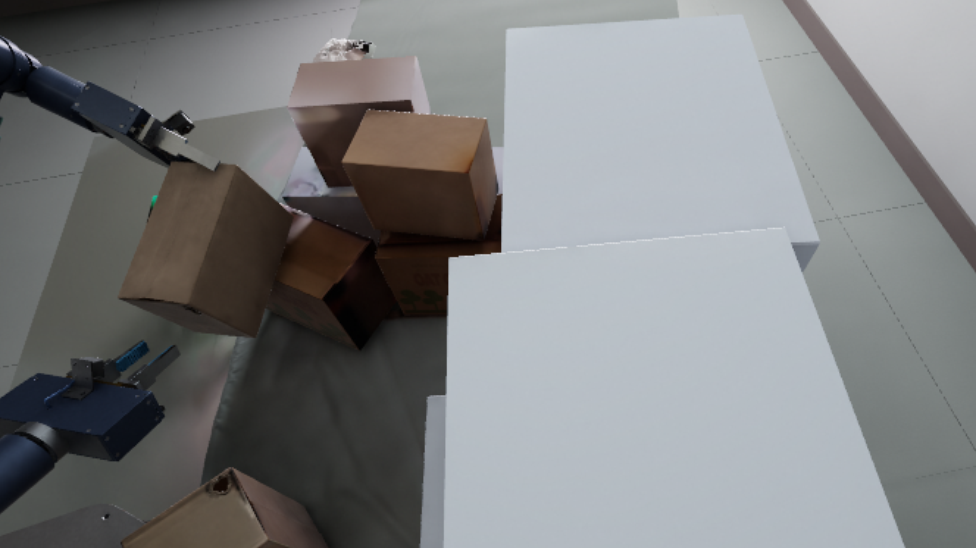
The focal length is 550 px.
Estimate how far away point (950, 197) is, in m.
1.65
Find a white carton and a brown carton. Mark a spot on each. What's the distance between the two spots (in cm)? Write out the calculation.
White carton: pixel (748, 532), depth ≈ 36.8 cm
Brown carton: pixel (443, 194), depth ≈ 80.6 cm
Gap in the image plane ≈ 44.0 cm
Depth gap = 80.6 − 36.8 = 43.8 cm
Distance = √(gap in the image plane² + depth gap²) = √(44.0² + 43.8²) = 62.1 cm
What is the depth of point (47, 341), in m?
1.66
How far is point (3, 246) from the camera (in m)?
1.86
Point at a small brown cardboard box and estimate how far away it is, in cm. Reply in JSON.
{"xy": [256, 529], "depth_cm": 64.3}
